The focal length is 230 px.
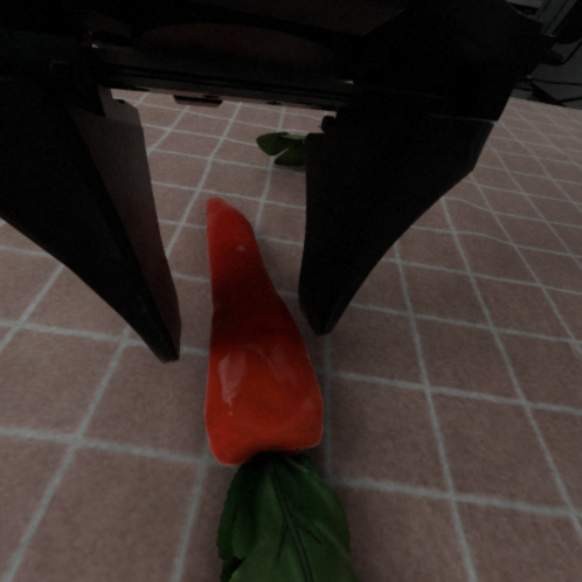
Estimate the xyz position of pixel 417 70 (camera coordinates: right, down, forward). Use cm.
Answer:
(3.1, -5.6, 6.6)

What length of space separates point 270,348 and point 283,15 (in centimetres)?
6.8

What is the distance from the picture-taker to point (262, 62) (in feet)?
0.17

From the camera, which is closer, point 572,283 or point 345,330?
point 345,330

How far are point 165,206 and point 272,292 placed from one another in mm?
112

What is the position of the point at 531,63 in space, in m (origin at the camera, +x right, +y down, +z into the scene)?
(0.415, -0.395, 0.474)

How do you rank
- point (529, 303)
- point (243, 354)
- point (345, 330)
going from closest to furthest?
1. point (243, 354)
2. point (345, 330)
3. point (529, 303)

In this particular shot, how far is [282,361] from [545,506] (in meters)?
0.12

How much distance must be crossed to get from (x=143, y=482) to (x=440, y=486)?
0.11 m

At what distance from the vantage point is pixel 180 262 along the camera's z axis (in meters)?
0.12

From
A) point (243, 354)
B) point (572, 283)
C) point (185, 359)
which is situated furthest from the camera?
point (572, 283)

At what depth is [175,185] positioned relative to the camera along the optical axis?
0.537 feet

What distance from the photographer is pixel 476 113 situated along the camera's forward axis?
2.79 inches

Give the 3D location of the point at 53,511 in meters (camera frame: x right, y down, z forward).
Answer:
(-0.076, 0.071, 0.062)

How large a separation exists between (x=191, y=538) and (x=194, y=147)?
23.8cm

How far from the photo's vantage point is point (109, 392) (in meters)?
0.08

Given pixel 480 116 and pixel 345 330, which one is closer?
pixel 480 116

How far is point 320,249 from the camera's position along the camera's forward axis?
8.7 cm

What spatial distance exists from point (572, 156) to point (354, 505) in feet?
1.46

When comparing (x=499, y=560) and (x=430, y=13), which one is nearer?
(x=430, y=13)

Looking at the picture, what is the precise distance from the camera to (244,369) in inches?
2.54

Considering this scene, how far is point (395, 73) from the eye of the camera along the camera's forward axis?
6.4 centimetres

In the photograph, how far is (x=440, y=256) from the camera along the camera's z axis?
0.17 meters
